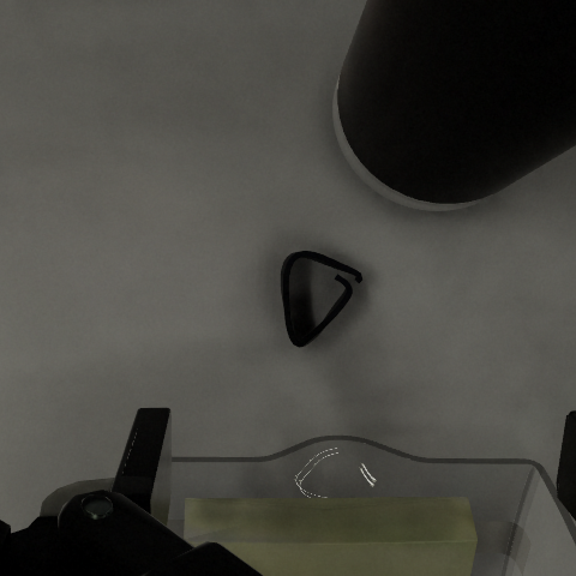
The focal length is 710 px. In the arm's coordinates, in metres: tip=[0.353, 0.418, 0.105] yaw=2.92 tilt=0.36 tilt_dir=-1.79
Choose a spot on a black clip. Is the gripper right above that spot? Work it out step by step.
Black clip: at (342, 300)
Going straight down, the gripper lands at: (318, 401)
Gap right in the picture ≈ 0.007 m
Gap up in the picture ≈ 0.034 m
Picture right, in the arm's axes = (cos(yaw), sin(yaw)) = (cos(2.92), sin(2.92)) = (-0.976, 0.220)
Picture up, in the arm's axes = (-sin(yaw), cos(yaw)) = (-0.220, -0.976)
Move = gap right * picture right + gap up * picture up = 0.007 * (-0.976, 0.220) + 0.034 * (-0.220, -0.976) = (-0.014, -0.032) m
Target = tip + move = (0.353, 0.418) + (-0.014, -0.032) = (0.339, 0.386) m
Distance to move = sqrt((-0.014)^2 + (-0.032)^2) = 0.035 m
Lined up (within 0.02 m)? 0.035 >= 0.02, so no
